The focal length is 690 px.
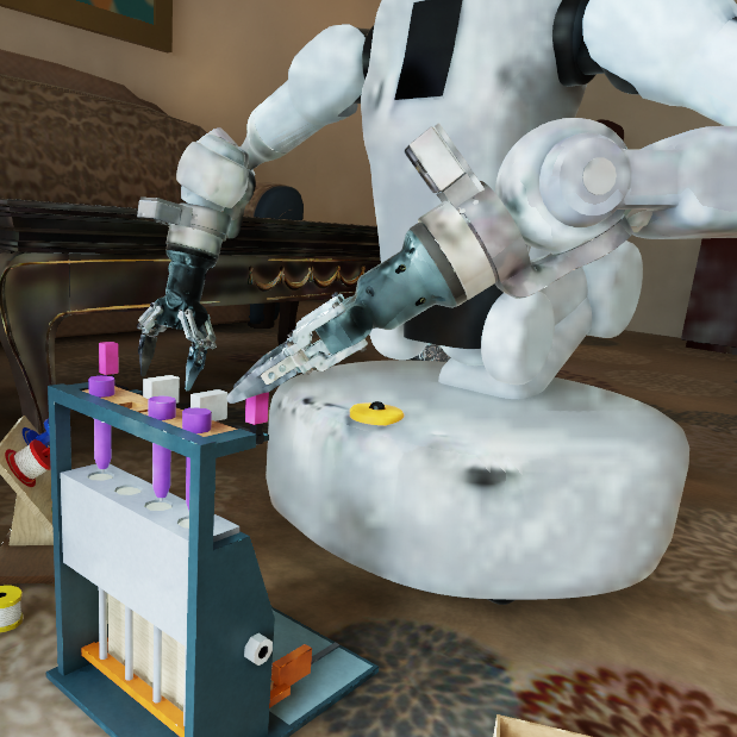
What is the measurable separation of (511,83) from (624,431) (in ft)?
1.53

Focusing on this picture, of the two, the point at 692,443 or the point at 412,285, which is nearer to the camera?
the point at 412,285

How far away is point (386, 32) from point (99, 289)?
2.372 feet

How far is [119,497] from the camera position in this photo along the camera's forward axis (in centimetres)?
62.0

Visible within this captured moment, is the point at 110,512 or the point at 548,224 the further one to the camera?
the point at 110,512

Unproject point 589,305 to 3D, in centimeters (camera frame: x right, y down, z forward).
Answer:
(37.1, -10.3, 122.0)

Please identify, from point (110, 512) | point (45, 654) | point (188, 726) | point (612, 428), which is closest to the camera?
point (188, 726)

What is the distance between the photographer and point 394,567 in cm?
88.9

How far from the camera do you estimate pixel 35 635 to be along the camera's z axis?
0.78m

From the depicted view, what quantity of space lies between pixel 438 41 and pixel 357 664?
73.9cm

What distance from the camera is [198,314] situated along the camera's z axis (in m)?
0.93

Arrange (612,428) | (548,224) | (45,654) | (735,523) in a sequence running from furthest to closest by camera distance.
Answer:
(735,523), (612,428), (45,654), (548,224)

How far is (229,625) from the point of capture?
0.58 metres

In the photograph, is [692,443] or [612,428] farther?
[692,443]

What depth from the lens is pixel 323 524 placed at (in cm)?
95.5

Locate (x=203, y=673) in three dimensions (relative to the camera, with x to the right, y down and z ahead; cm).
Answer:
(-14.2, 26.2, 56.4)

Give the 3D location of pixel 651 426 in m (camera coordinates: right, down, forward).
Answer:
(0.394, 0.085, 1.004)

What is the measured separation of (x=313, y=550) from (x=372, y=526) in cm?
22.4

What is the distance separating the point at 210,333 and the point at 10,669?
1.553ft

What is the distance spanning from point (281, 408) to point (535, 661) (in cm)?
49.2

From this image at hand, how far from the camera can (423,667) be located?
81.2cm

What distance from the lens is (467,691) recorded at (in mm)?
778

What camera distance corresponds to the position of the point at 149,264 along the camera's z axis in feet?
4.58
